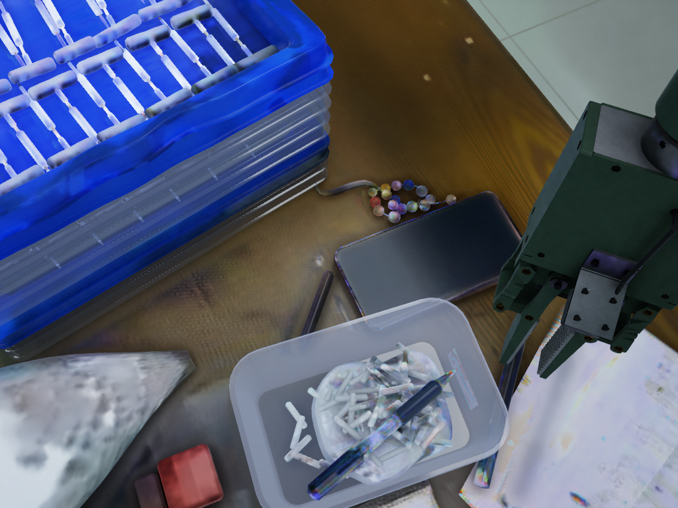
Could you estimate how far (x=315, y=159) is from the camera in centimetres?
58.1

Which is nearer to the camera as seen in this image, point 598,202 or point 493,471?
point 598,202

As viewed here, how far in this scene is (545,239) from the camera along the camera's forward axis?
1.211ft

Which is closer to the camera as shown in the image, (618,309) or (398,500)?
(618,309)

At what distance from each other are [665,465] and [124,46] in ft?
1.713

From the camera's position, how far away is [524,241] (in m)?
0.395

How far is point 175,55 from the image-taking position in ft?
1.562

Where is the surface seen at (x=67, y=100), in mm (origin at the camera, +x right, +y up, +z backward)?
(-186, 105, -450)

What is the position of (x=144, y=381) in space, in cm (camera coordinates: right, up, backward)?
(-15.2, -10.0, -51.3)

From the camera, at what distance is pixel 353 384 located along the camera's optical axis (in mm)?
517

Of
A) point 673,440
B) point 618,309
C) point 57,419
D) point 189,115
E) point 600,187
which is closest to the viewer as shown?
point 600,187

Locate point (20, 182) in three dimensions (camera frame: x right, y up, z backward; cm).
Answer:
(-20.1, 4.5, -41.7)

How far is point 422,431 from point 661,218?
25.1 cm

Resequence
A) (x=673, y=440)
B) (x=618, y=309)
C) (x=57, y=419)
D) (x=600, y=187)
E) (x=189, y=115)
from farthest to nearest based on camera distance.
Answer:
(x=673, y=440) → (x=57, y=419) → (x=189, y=115) → (x=618, y=309) → (x=600, y=187)

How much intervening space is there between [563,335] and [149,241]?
31.8 centimetres

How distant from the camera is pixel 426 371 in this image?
526mm

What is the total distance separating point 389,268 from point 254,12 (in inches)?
9.28

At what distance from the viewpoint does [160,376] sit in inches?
20.47

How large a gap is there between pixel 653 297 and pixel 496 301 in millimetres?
96

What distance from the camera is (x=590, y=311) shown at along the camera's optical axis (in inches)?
14.52

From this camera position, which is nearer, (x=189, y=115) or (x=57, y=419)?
(x=189, y=115)

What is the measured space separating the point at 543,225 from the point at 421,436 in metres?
0.214

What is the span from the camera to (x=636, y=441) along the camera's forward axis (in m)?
0.525
